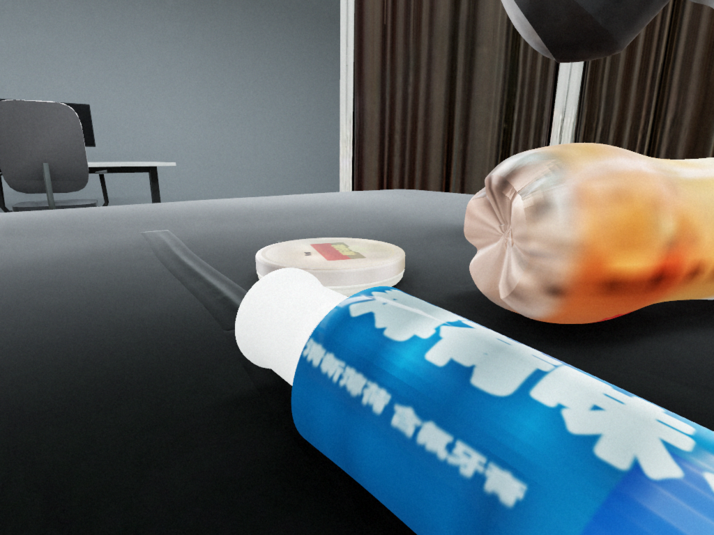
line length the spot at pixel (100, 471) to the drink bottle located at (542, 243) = 5.1 in
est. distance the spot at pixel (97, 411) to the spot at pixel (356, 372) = 3.1 in
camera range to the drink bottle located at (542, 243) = 5.2 in
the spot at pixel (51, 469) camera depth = 3.5 in
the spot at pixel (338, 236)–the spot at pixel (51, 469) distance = 10.6 in
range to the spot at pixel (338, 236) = 13.6 in
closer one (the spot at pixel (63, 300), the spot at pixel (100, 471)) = The spot at pixel (100, 471)
